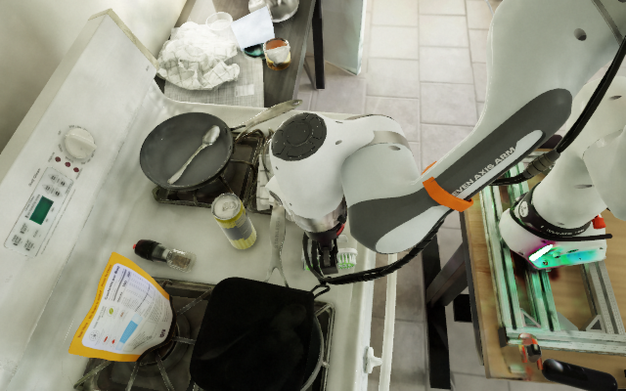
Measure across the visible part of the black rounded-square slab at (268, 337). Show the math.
Real span ≈ 17.6 cm
Opposite edges: (198, 331), (310, 341)
Apparent span = √((310 - 198)² + (341 - 331)²) = 112 px
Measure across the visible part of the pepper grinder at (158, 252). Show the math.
Real span ≈ 12.7 cm
Opposite edges: (134, 245), (194, 264)
Apparent span = √((194 - 134)² + (264 - 245)²) = 63 px
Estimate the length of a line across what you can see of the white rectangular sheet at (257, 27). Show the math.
Real span ≈ 14.2 cm
Opposite edges: (235, 37), (271, 21)
Apparent span = √((271 - 235)² + (37 - 21)²) = 39 px
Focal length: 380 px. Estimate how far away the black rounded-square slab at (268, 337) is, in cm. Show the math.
Distance = focal length × real span / apparent span = 380 × 17.6 / 112 = 59.7 cm
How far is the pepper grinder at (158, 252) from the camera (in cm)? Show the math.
Distance = focal length × real span / apparent span = 380 × 12.7 / 63 = 76.6 cm
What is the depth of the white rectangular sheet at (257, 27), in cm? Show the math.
Distance = focal length × real span / apparent span = 380 × 14.2 / 39 = 138.4 cm
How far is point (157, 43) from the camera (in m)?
1.347
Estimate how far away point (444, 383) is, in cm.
134.2
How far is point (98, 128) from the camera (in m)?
0.731
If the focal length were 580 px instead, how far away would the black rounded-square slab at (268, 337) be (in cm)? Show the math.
Distance = focal length × real span / apparent span = 580 × 17.6 / 112 = 91.1 cm
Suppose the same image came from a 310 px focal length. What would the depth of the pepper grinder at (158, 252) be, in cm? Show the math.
Distance = focal length × real span / apparent span = 310 × 12.7 / 63 = 62.5 cm
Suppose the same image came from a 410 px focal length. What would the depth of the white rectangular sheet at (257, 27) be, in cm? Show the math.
Distance = focal length × real span / apparent span = 410 × 14.2 / 39 = 149.3 cm
